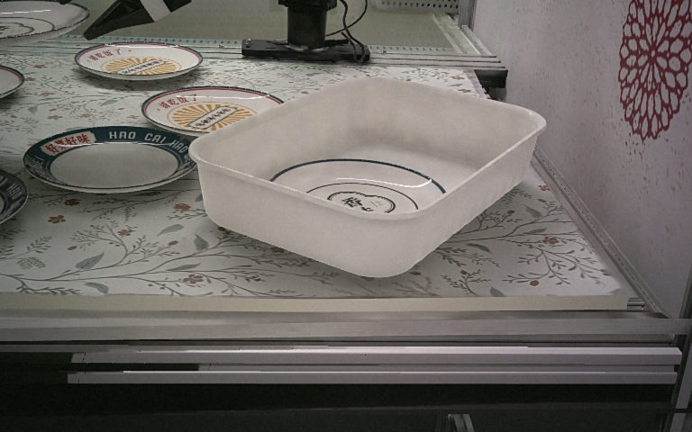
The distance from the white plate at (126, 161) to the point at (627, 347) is 54.4 cm.
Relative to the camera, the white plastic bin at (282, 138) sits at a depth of 94.9 cm.
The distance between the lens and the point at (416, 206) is 88.3 cm.
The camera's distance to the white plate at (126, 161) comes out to 95.9 cm.
